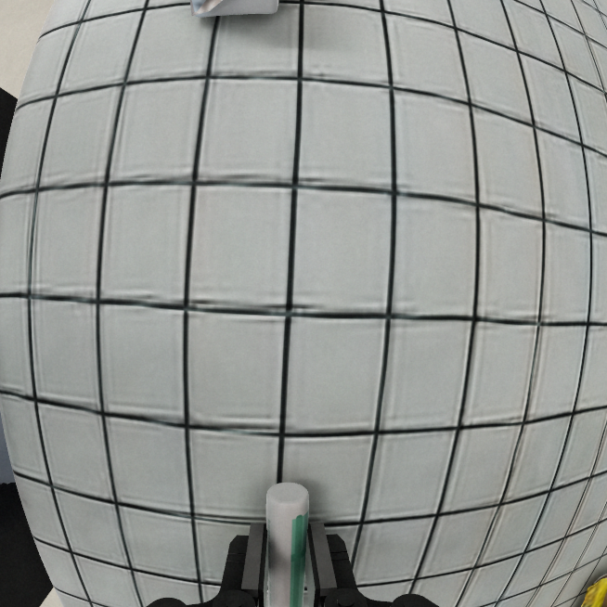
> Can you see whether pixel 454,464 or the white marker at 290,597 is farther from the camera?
Pixel 454,464.
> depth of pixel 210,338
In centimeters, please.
12.3 cm.
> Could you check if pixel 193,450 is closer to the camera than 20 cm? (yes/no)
Yes.
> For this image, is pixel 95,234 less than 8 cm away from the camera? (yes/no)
No.
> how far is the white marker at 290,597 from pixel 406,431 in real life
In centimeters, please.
8.4 cm.
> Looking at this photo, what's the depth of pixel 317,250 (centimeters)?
12.4 cm.
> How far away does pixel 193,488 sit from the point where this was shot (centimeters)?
12.7 cm.
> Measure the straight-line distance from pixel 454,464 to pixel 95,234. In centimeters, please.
17.9 cm.
